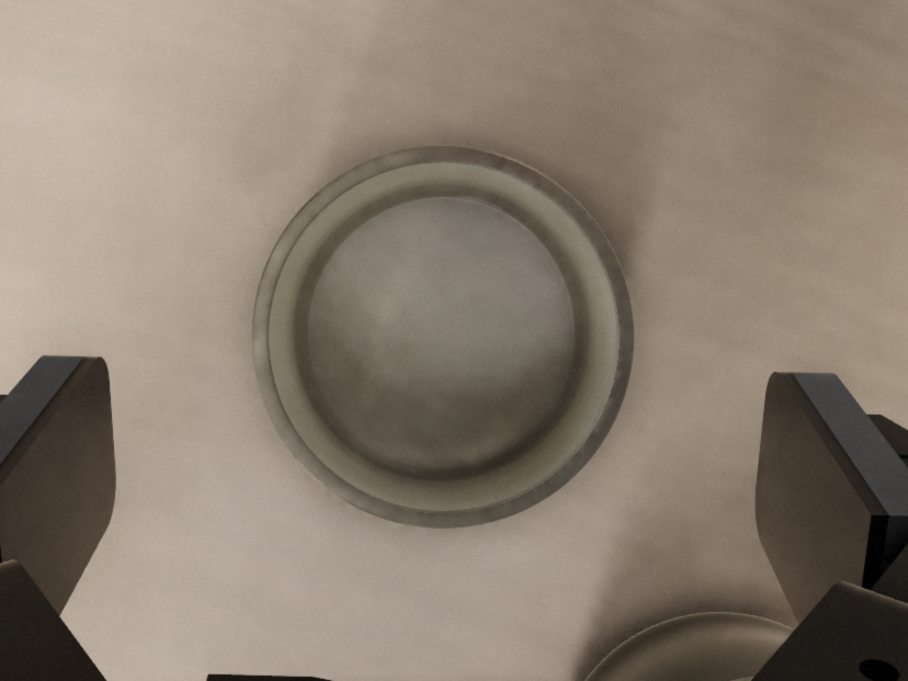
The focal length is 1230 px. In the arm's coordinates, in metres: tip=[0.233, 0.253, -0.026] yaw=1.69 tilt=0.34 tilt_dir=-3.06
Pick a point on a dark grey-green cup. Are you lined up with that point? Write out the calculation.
Dark grey-green cup: pixel (460, 295)
Where the gripper would land: (433, 392)
Gap right in the picture ≈ 0.005 m
Gap up in the picture ≈ 0.017 m
Picture right, in the arm's axes = (cos(yaw), sin(yaw)) = (cos(1.69), sin(1.69)) = (-0.119, 0.993)
Picture up, in the arm's axes = (-sin(yaw), cos(yaw)) = (-0.993, -0.119)
Move = gap right * picture right + gap up * picture up = 0.005 * (-0.119, 0.993) + 0.017 * (-0.993, -0.119) = (-0.017, 0.003) m
Goal = tip + move = (0.233, 0.253) + (-0.017, 0.003) = (0.216, 0.256) m
Length of the move = sqrt((-0.017)^2 + 0.003^2) = 0.017 m
Lined up (within 0.02 m)? 0.017 < 0.02, so yes
